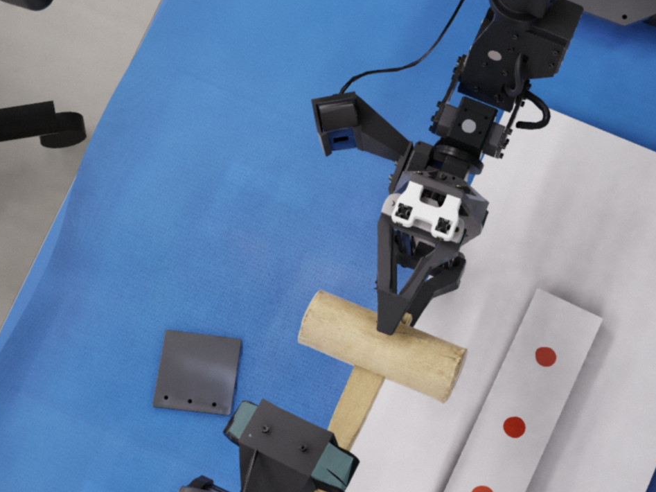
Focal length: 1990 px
(1) How far does the camera sit from the wooden hammer seen at (418, 370), in metres?
Solution: Approx. 1.44 metres
(2) How far does the camera sit from the thin plate seen at (195, 378), in metres?
Solution: Approx. 1.58 metres
(3) How far does the camera sit from the spot at (638, 159), in metres?
Solution: Approx. 1.61 metres
(4) How far does the camera sit from the spot at (398, 179), in metres?
Solution: Approx. 1.48 metres
(5) How far does the camera sit from the spot at (379, 348), in metres?
Solution: Approx. 1.44 metres
(6) How far does the camera sit from the spot at (197, 46), in metres?
Solution: Approx. 1.67 metres
(7) Distance from the thin plate seen at (195, 378) to the wooden hammer seen at (418, 370), in metres?
Solution: Approx. 0.23 metres
